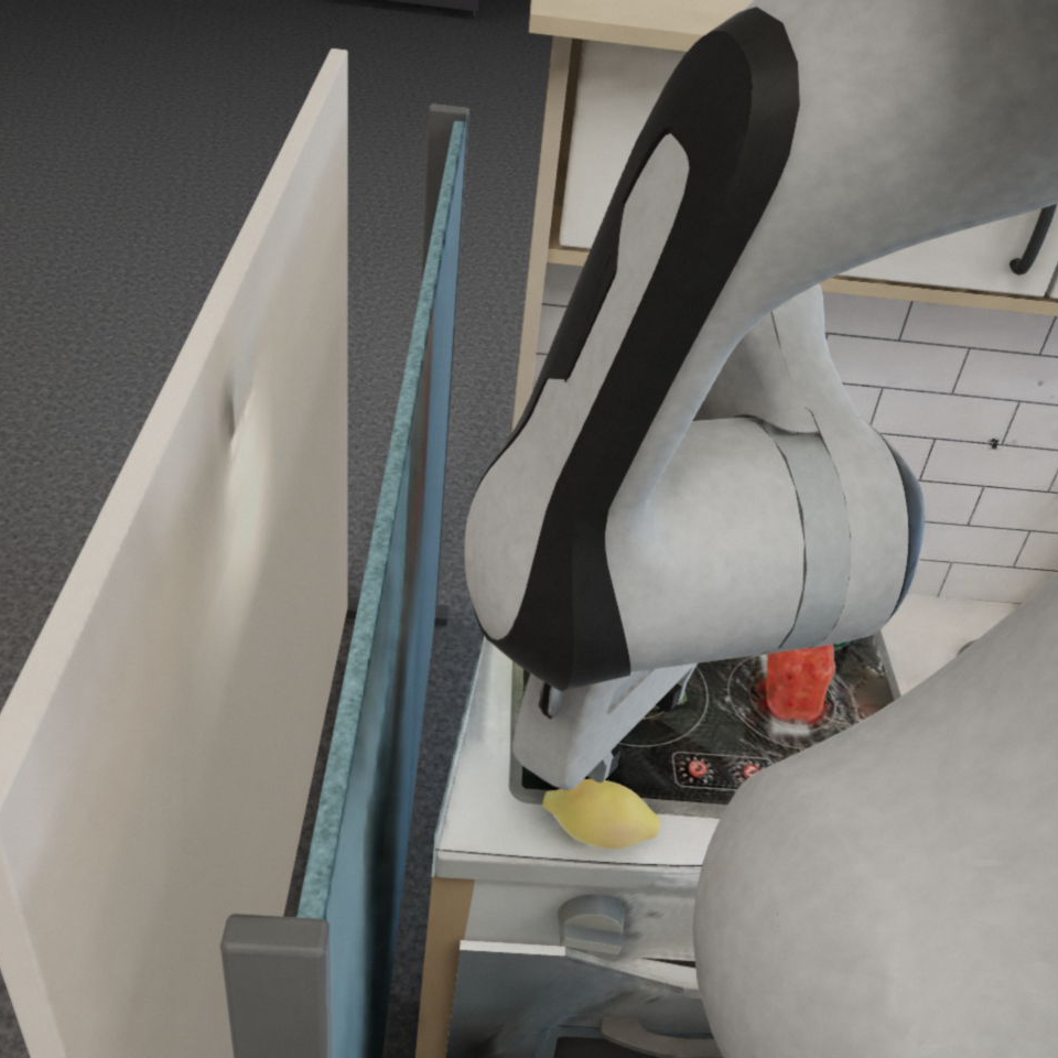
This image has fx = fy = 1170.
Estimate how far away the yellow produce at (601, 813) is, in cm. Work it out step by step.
Real span ≈ 7.1 cm
Endpoints: (543, 799), (658, 828)
Span in the image = √((658 - 543)² + (828 - 799)²) = 119 px
Depth = focal length × real span / span in the image = 1170 × 7.1 / 119 = 69.8 cm
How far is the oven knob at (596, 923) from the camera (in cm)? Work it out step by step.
Real span ≈ 4.1 cm
Endpoints: (557, 921), (623, 925)
Span in the image = √((623 - 557)² + (925 - 921)²) = 66 px
Depth = focal length × real span / span in the image = 1170 × 4.1 / 66 = 72.7 cm
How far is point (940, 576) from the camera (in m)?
0.92
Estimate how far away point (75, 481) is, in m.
1.93
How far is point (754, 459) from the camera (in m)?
0.43
